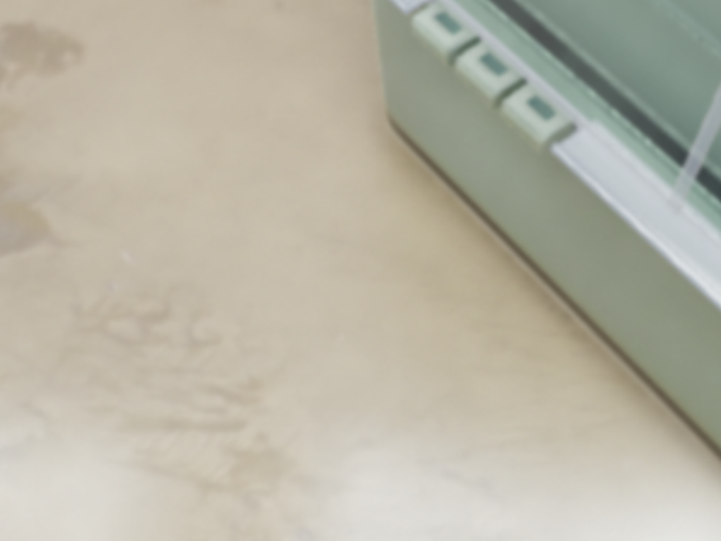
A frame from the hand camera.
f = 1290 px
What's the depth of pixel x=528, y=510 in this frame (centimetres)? ~39.6 cm
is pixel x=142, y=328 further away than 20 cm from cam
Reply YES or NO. YES
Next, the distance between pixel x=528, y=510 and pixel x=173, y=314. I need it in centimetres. ~13.7 cm
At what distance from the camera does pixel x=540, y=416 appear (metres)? ~0.413 m
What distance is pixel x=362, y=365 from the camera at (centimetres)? ~42.6 cm
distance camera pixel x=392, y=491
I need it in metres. ~0.402 m
